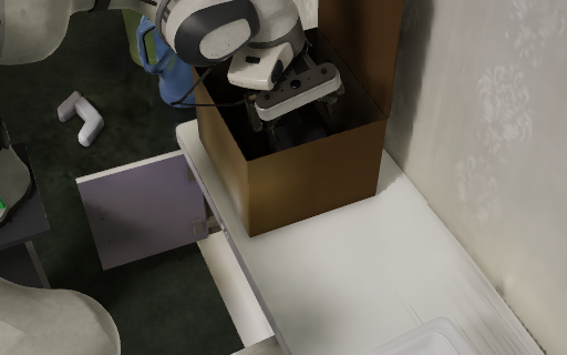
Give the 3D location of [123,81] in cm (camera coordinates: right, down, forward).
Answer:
(-48.4, -29.0, 222.4)

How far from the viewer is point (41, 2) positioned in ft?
2.552

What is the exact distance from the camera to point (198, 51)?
0.909m

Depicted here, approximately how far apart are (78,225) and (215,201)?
689 mm

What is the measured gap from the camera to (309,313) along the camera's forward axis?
1.148 m

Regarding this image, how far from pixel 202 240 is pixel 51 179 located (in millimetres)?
551

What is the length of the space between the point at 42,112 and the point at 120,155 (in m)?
0.303

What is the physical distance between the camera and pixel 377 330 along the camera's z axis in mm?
1129

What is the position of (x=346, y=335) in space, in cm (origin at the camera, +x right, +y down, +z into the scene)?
(9.5, 24.1, 112.2)

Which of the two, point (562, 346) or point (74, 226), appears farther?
point (74, 226)

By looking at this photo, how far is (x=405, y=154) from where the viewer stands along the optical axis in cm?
131.7

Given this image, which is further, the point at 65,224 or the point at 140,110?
the point at 140,110

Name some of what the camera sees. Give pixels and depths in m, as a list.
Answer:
- cabinet door (174, 201): 1.521 m
- white angular block (94, 123): 2.054 m

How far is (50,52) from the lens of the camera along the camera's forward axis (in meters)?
0.823

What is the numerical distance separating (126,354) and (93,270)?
0.249 meters

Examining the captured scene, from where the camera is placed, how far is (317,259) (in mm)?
1217

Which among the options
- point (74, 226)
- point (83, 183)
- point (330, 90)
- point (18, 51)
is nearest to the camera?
point (18, 51)

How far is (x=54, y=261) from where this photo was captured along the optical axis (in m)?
1.782
